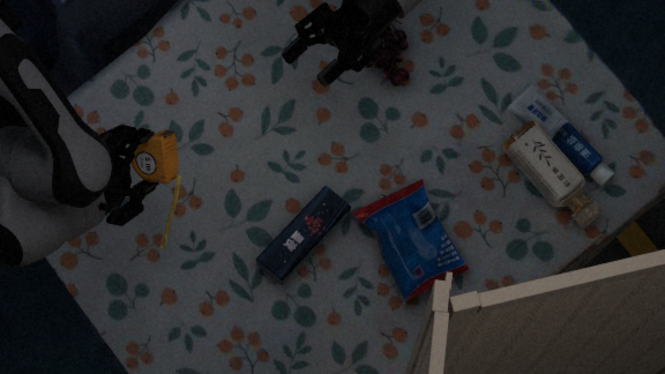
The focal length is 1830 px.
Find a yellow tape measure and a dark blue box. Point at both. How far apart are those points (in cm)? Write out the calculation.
Yellow tape measure: at (154, 154), depth: about 263.4 cm
Dark blue box: at (288, 255), depth: about 281.3 cm
Difference across the image: about 24.0 cm
Depth difference = 281.3 - 263.4 = 17.9 cm
Straight-line distance = sqrt(difference across the image^2 + depth difference^2) = sqrt(24.0^2 + 17.9^2) = 29.9 cm
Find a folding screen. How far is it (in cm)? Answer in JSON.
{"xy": [602, 363], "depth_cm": 267.4}
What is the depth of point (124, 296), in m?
2.844
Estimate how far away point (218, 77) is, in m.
2.912
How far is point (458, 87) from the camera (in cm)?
291.0
